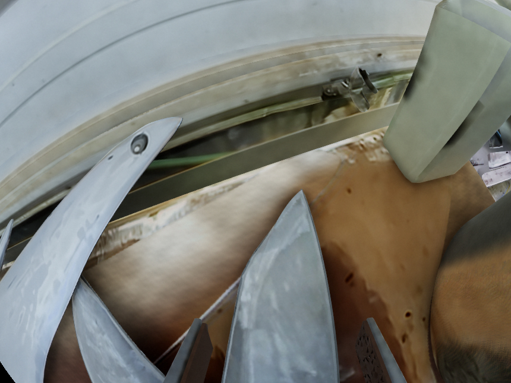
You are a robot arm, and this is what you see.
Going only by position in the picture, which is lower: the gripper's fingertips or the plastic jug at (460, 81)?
the gripper's fingertips
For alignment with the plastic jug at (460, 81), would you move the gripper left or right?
right
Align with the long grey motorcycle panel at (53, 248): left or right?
left
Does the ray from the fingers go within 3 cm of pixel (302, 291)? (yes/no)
yes
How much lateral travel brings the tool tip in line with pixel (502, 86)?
right: 152 mm
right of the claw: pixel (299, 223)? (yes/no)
yes
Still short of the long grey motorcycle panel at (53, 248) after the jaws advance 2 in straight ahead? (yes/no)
no
